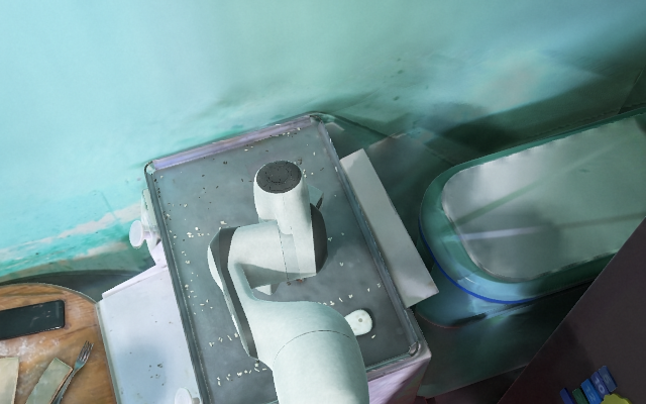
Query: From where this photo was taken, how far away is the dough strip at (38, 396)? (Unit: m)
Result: about 1.48 meters
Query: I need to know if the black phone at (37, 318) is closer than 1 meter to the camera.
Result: no
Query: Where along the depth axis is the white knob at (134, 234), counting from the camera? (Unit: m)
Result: about 1.43 meters
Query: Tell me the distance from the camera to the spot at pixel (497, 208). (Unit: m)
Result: about 1.58 meters
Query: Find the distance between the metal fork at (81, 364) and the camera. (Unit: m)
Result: about 1.52 meters
